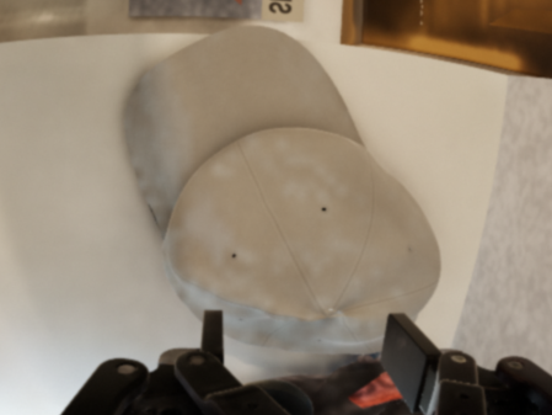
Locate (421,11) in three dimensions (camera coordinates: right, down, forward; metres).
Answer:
(0.149, -0.197, 0.403)

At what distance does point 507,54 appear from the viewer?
423 mm

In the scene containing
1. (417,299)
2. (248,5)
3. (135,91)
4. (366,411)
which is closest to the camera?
(417,299)

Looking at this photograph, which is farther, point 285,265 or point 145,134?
point 145,134

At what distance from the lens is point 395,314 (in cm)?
16.0

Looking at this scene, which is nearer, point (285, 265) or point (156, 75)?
point (285, 265)

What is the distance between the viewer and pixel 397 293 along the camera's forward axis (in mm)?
259

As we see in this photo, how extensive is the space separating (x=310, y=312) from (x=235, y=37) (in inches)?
7.16

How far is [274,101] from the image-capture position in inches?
11.52

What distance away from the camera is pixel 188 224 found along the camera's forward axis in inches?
10.76

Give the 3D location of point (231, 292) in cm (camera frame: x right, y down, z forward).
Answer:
(-2.5, 4.8, 24.8)

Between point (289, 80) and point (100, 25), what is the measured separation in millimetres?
253

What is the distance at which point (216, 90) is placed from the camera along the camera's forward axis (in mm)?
284

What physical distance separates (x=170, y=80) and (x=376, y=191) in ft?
0.50

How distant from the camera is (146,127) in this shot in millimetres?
296

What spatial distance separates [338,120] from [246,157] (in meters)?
0.08

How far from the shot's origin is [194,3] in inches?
16.67
